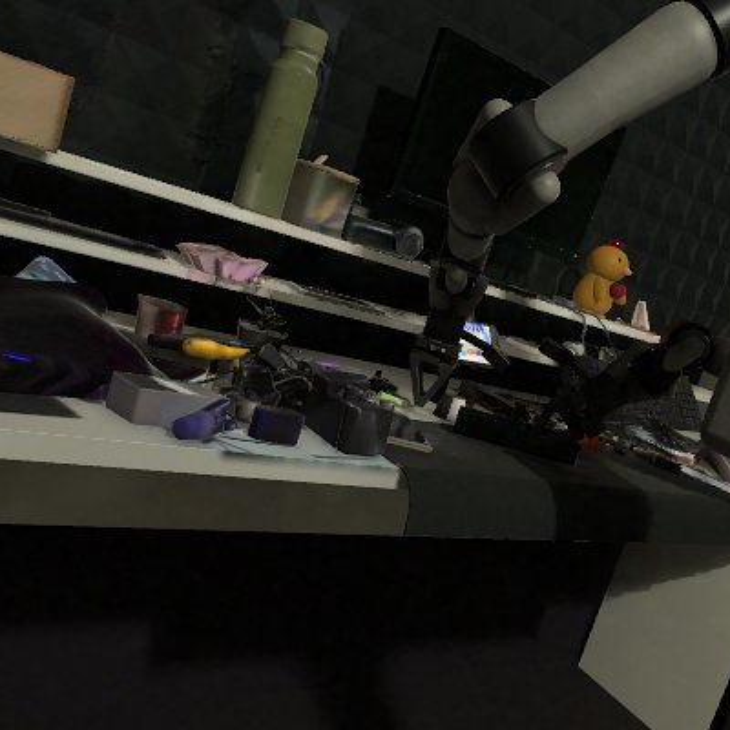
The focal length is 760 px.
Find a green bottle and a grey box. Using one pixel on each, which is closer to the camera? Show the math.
Green bottle: pixel (276, 112), depth ≈ 104.8 cm
Grey box: pixel (137, 391), depth ≈ 70.8 cm
Comparison: 70.8 < 104.8
Answer: grey box
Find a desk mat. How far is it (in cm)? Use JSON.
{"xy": [628, 506], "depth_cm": 106.3}
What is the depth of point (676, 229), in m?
1.858
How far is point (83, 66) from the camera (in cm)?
105.8
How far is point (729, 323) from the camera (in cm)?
210.1
